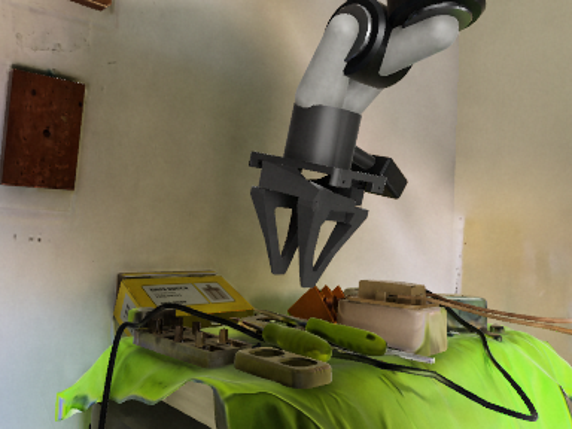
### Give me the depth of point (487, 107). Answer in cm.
122.7

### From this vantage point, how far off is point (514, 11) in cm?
119.6

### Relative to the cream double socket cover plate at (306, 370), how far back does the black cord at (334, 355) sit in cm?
10.6

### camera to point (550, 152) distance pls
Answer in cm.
112.8

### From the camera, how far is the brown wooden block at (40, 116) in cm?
58.8

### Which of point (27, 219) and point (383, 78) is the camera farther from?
point (27, 219)

